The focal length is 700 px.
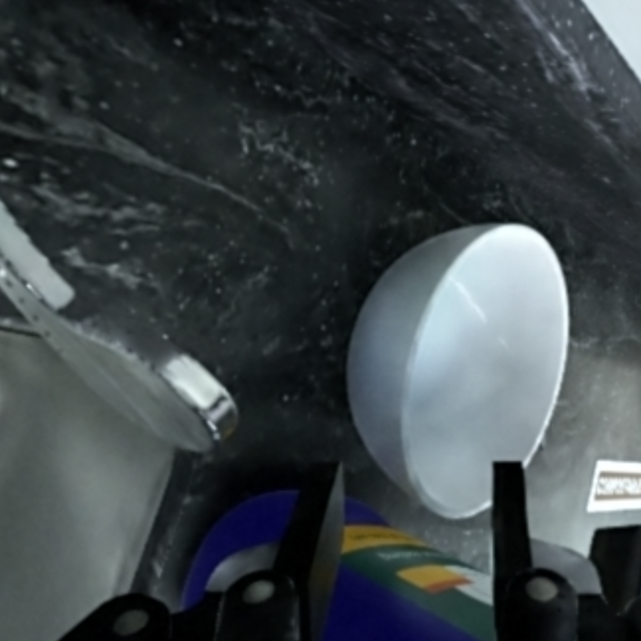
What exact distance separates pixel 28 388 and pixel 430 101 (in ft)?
0.683

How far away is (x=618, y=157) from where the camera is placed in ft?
0.832

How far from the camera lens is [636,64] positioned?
0.206m

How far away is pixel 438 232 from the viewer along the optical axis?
0.324 m

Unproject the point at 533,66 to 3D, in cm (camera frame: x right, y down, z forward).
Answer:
(6.6, -7.9, 19.9)

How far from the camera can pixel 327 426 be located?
0.985 feet

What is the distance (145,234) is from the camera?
0.743ft

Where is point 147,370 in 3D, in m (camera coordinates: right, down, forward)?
(-0.025, 0.006, 0.119)

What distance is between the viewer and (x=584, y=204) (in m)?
0.343

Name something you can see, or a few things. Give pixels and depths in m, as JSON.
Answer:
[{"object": "white bowl", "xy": [448, 337], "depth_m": 0.333}]

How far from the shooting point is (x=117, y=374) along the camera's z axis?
0.131 metres

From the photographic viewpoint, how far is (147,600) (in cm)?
13.8
